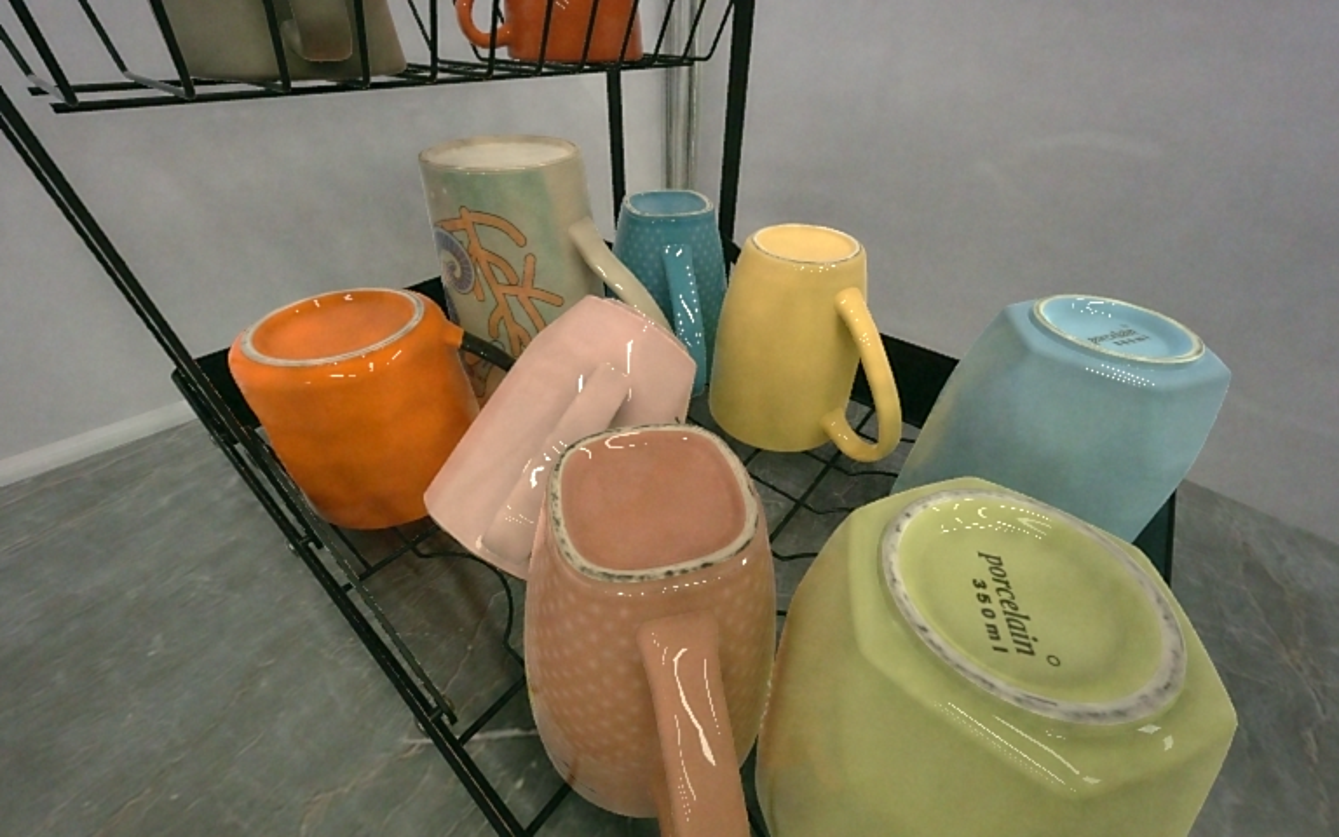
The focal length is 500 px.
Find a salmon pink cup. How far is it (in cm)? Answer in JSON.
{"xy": [616, 717], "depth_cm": 11.9}
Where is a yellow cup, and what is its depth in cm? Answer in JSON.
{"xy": [794, 387], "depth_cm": 25.2}
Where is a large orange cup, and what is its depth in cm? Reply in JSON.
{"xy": [342, 381], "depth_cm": 19.0}
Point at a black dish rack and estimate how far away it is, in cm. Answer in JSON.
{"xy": [227, 400], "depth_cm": 28.1}
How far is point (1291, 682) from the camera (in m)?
0.213
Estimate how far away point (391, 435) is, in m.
0.210
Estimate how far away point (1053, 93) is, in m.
0.312
